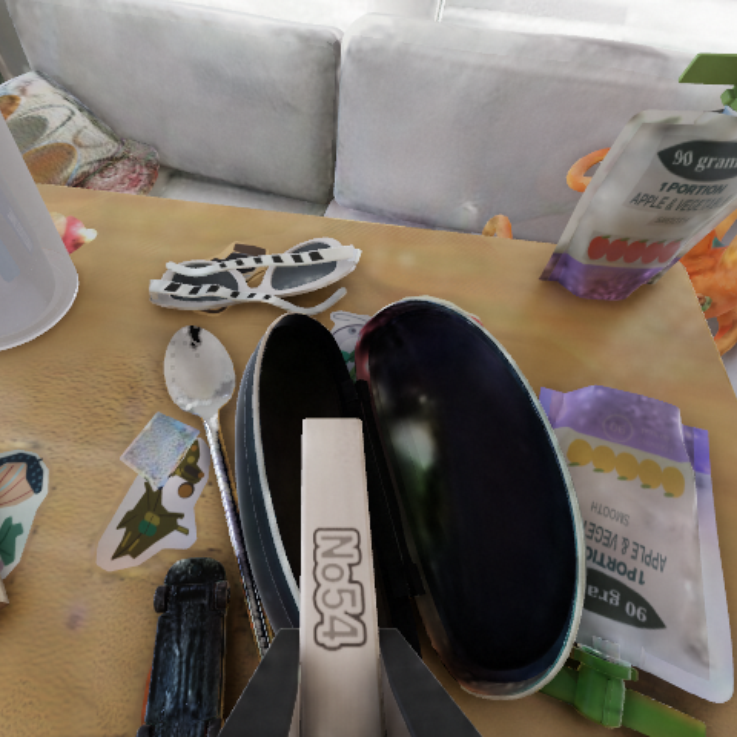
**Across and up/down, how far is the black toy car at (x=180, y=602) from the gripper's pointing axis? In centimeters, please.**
5.2 left and 4.9 down

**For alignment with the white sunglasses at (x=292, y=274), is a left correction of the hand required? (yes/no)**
yes

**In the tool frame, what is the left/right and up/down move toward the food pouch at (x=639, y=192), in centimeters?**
15.8 right and 11.2 up

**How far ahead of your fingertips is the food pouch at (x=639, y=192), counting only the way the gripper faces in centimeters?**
15.4

